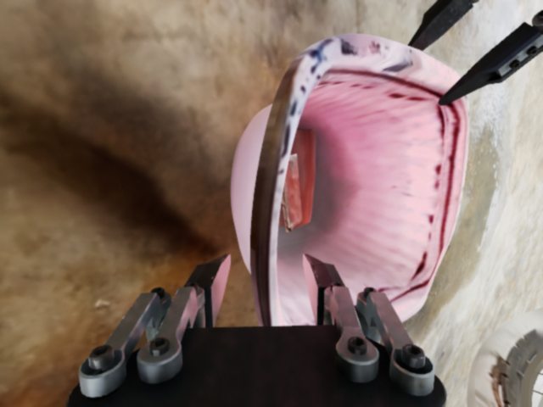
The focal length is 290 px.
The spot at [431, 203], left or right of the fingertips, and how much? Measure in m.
right: 0.150 metres
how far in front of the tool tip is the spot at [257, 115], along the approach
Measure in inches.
around 1.8 inches
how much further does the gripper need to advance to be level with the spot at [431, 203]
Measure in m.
around 0.084 metres
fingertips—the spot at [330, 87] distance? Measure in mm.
around 129 millimetres
